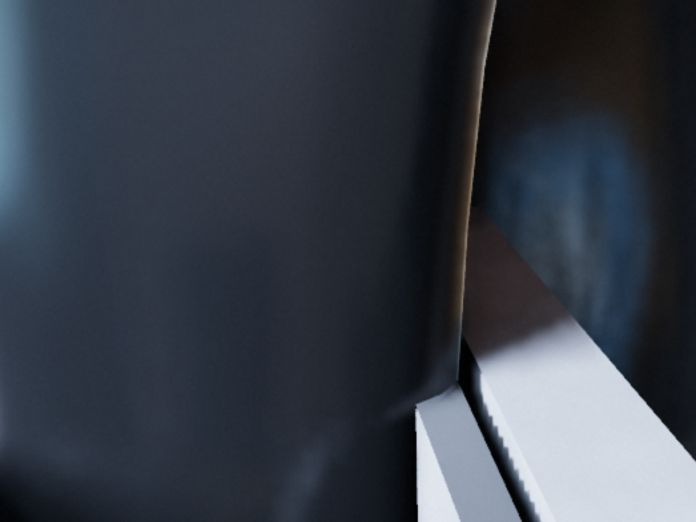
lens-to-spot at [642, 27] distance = 8 centimetres
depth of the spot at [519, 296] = 7 centimetres
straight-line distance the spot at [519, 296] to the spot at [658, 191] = 2 centimetres
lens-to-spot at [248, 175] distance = 6 centimetres
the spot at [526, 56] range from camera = 8 centimetres
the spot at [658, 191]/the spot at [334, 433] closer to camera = the spot at [334, 433]
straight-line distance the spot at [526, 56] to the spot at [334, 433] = 3 centimetres
